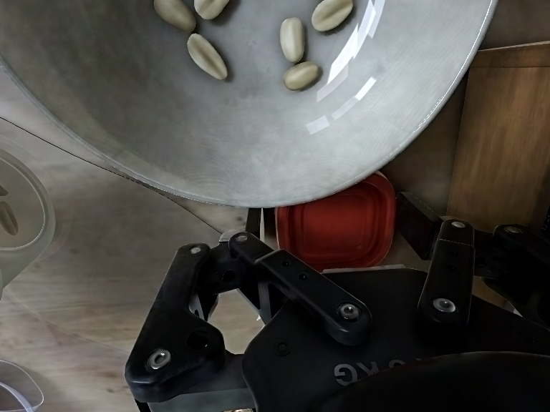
From the camera, how far is the peanut located at <288, 37> (centimeters)? Answer: 11.5
How long would a straight line from point <240, 162> to the peanut located at <288, 37> be (centimeters)? Answer: 5.5
How much distance separates the camera from point <240, 162> (centimeters)? Answer: 12.2
Can you tell me which is farther away, point <341, 361> or point <549, 56>? Answer: point <549, 56>
What is the depth value of point <233, 182> (centimeters)? Answer: 11.4
If you measured from the camera, how much farther would point <180, 44> be than point <440, 97> (centimeters)? Answer: 2.9
